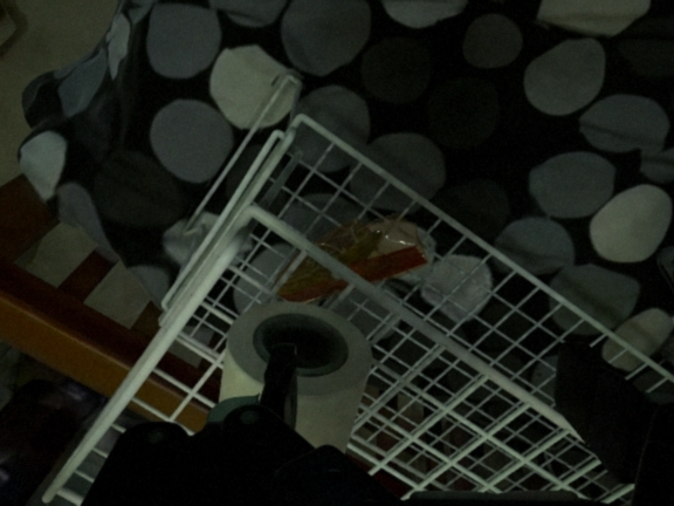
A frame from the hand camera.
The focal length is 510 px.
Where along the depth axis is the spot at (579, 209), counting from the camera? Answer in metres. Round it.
It's 0.56 m away.
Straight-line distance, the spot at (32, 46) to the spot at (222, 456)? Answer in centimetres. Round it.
156 cm
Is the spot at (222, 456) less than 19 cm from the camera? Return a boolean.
True
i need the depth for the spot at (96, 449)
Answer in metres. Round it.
Its depth is about 0.30 m.
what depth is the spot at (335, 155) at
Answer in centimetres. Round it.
Maybe 54 cm.
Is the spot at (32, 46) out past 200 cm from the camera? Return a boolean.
False
